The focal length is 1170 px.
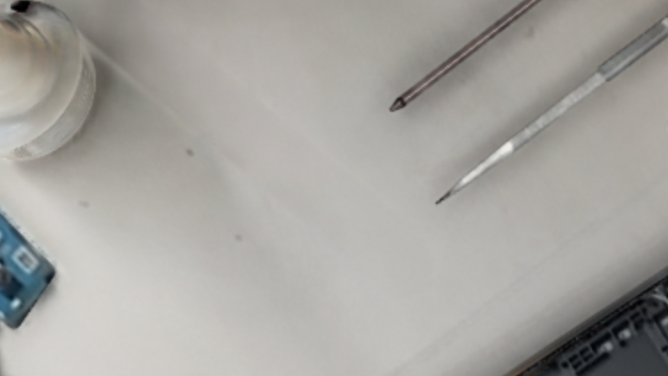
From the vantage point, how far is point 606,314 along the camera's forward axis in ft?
1.040

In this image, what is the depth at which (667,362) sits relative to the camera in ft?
1.058

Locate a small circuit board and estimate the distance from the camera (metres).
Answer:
[13, 268], 0.305 metres

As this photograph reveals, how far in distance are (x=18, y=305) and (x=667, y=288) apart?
0.578ft

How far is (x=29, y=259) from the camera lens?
0.306 metres

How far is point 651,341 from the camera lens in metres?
0.323

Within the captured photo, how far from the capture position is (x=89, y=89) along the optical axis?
0.957ft

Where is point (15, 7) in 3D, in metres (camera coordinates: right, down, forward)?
(-0.070, -0.039, 0.256)

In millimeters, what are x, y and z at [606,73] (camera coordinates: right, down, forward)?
(75, -32, 323)

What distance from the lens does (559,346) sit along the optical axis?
315mm

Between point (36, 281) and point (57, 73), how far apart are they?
0.073 metres

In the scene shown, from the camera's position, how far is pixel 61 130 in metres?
0.281

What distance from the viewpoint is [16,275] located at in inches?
12.01
